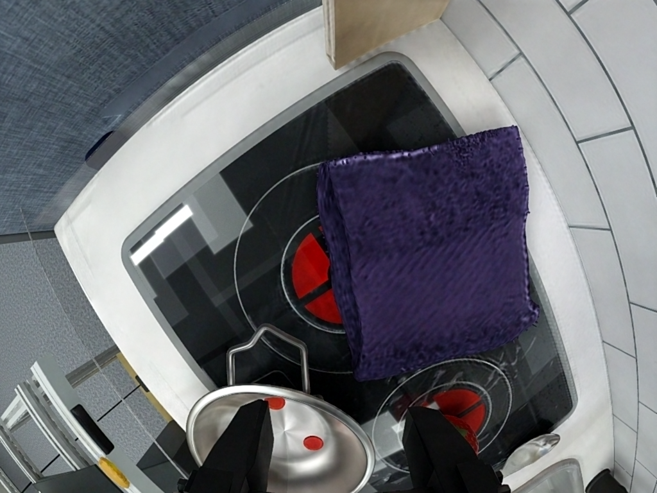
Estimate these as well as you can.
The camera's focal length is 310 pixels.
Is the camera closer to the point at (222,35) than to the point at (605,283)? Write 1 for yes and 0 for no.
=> 0
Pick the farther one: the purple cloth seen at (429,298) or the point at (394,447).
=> the point at (394,447)
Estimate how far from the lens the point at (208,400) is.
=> approximately 12.3 cm
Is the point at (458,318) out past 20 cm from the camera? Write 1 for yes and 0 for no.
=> 0
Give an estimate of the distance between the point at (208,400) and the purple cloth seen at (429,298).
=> approximately 11.4 cm
